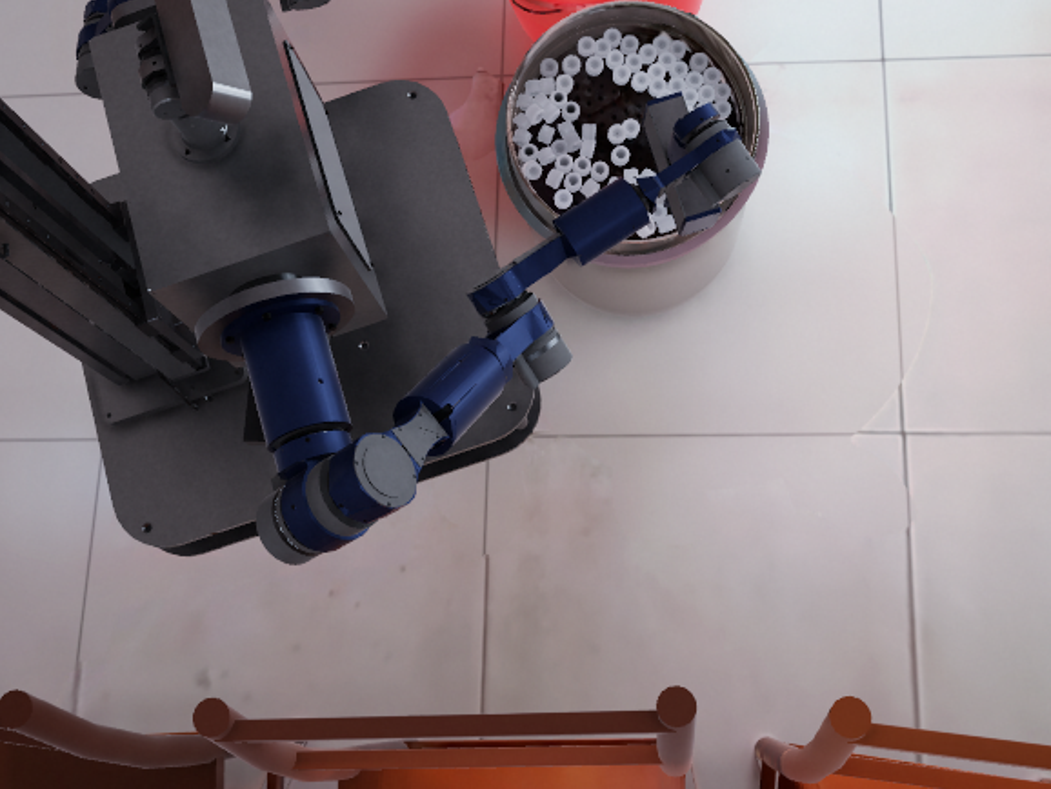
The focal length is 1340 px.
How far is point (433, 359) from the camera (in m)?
1.676
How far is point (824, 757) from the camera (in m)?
1.122
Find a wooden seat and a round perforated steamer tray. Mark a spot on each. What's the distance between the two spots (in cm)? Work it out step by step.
Wooden seat: at (539, 771), depth ≈ 151.3 cm
Round perforated steamer tray: at (597, 102), depth ≈ 180.1 cm
Gap in the image plane ≈ 81.3 cm
Depth gap = 180.1 - 151.3 = 28.8 cm
Total distance = √(gap in the image plane² + depth gap²) = √(81.3² + 28.8²) = 86.3 cm
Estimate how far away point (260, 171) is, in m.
1.257
